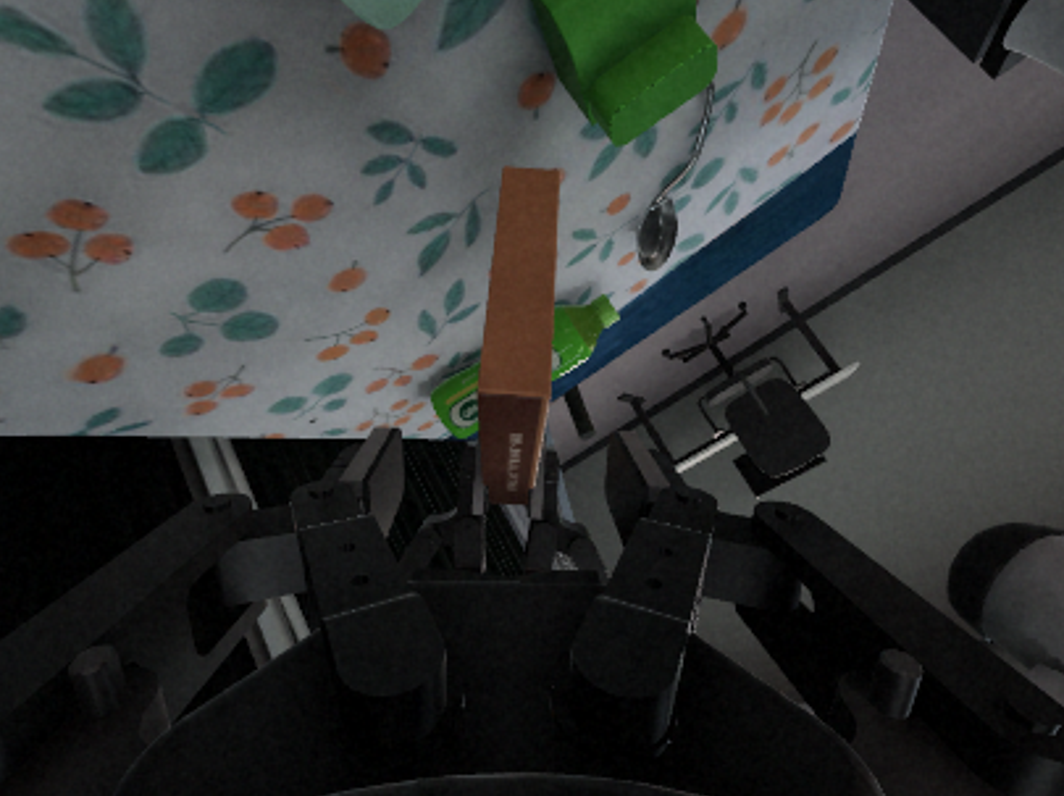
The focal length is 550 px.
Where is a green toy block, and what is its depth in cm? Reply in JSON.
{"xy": [647, 24], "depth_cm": 24.7}
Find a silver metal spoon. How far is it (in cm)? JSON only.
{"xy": [663, 221], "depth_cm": 48.2}
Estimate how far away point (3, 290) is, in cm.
25.2
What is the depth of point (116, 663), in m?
0.07
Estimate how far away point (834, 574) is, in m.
0.09
